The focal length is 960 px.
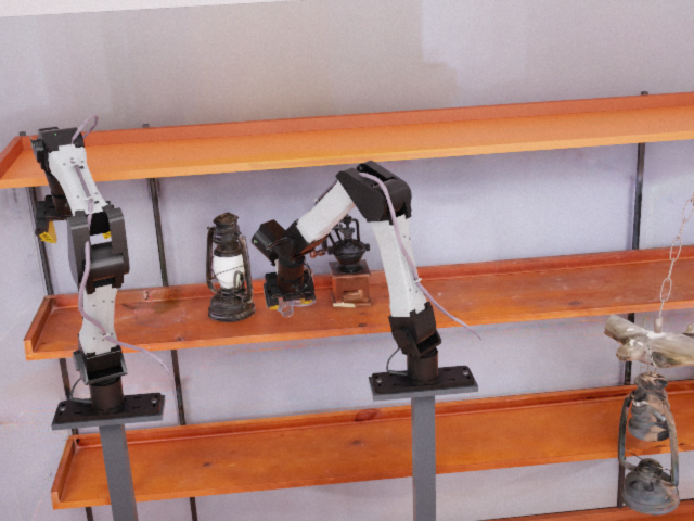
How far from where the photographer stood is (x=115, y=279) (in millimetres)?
1673

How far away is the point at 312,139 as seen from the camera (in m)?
2.20

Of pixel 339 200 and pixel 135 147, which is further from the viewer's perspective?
pixel 135 147

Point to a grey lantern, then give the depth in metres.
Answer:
[654,407], 2.205 metres

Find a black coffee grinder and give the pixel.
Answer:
[343, 291]

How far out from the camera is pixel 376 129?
2.25m

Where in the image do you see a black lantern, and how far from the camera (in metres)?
(232, 269), 2.218 metres

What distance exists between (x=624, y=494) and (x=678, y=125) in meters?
0.89

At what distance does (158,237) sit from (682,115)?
128.2 centimetres

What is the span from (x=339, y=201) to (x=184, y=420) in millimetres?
934

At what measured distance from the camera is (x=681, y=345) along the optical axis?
216.7cm

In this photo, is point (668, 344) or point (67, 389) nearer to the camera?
point (668, 344)

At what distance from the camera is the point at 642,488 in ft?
7.49

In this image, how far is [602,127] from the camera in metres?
2.18

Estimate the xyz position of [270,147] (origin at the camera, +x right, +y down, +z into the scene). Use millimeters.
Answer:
(-171, -254, 2149)

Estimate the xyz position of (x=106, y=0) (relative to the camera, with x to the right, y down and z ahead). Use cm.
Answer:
(-53.9, -58.3, 215.5)

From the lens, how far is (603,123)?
221.9 cm

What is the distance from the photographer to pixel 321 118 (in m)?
2.26

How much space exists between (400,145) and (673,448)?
3.096 ft

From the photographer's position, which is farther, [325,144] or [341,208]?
[325,144]
